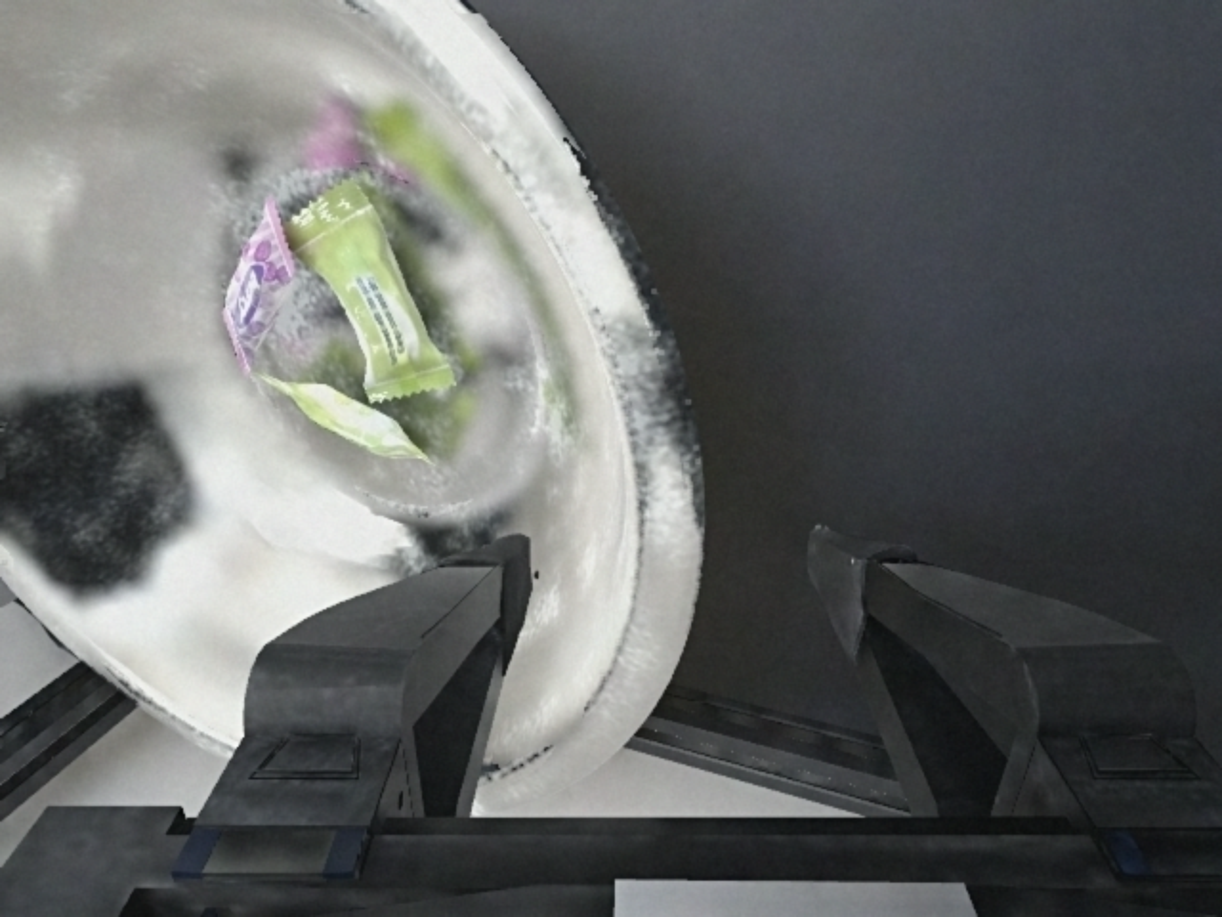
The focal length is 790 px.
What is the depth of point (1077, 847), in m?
0.08
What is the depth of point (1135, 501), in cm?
20.2
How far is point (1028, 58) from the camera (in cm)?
16.9
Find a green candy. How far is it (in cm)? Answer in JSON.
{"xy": [392, 440], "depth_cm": 24.8}
